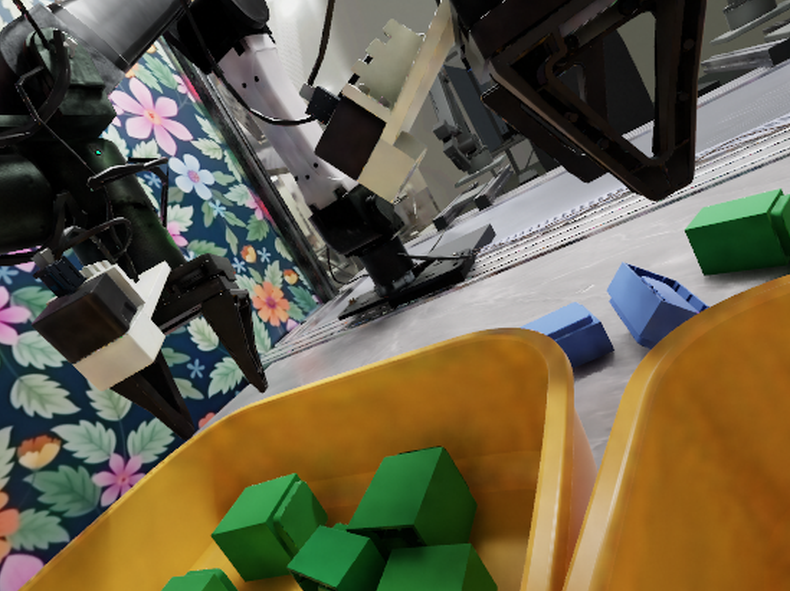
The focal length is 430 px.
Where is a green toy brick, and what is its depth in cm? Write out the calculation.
Pixel: (288, 512)
Opposite edges: (237, 572), (304, 481)
Apparent span = sqrt((304 - 237)^2 + (572 - 481)^2) = 113 px
Real span ≈ 5.5 cm
Depth = focal length * real span / apparent span = 430 * 5.5 / 113 = 20.9 cm
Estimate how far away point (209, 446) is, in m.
0.271
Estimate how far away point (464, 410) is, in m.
0.199
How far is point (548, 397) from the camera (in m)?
0.119
